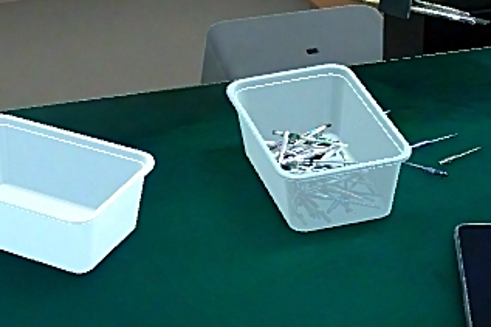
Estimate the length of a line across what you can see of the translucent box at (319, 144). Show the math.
Real size ~ 12.8 cm
Edge pixels: (254, 166), (390, 122)
Apparent size = sqrt((390 - 254)**2 + (166 - 122)**2) = 143 px
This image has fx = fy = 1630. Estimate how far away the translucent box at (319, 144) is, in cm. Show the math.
Depth = focal length * real size / apparent size = 1630 * 12.8 / 143 = 145.9 cm
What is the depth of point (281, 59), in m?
2.317
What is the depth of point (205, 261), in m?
1.316
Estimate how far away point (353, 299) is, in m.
1.261
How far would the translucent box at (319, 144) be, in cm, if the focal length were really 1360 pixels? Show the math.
Depth = focal length * real size / apparent size = 1360 * 12.8 / 143 = 121.7 cm
